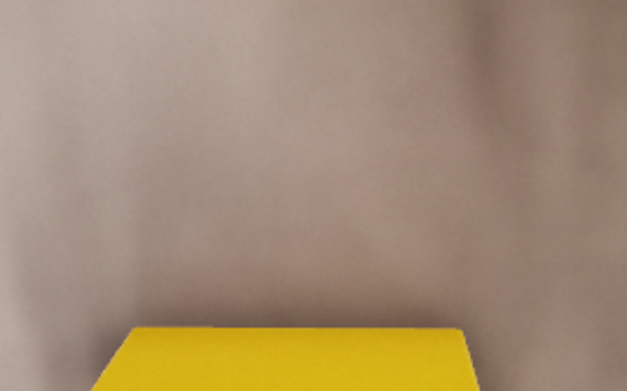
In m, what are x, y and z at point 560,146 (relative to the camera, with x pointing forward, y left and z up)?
(0.171, -0.044, 0.009)

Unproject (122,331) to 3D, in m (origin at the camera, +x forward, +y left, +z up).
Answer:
(0.184, 0.035, -0.025)

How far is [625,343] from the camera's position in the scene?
7.06 inches

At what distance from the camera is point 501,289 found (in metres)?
0.178

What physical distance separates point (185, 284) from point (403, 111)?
5.1 cm

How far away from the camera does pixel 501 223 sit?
6.90 inches

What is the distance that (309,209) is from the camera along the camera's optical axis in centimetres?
17.7

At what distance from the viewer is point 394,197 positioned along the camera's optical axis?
0.575ft

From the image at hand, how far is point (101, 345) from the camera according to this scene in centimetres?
18.5

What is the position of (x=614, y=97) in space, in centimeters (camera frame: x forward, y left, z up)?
(16.9, -5.3, 1.7)

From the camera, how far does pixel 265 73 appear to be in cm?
17.1

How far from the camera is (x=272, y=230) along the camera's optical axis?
0.584ft

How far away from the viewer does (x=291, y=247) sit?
7.03 inches
